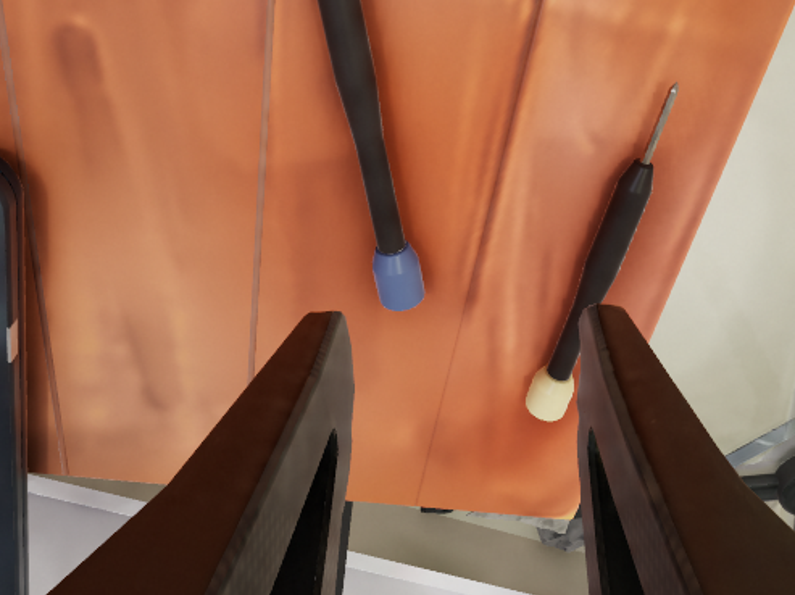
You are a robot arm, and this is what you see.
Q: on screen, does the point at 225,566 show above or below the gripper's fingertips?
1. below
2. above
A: 1
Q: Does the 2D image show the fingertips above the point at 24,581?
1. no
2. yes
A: 2
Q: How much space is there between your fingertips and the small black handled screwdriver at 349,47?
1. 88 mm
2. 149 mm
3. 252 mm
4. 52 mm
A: 1
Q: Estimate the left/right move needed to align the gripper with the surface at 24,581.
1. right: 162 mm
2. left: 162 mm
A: 2
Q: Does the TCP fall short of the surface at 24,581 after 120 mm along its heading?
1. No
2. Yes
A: 1
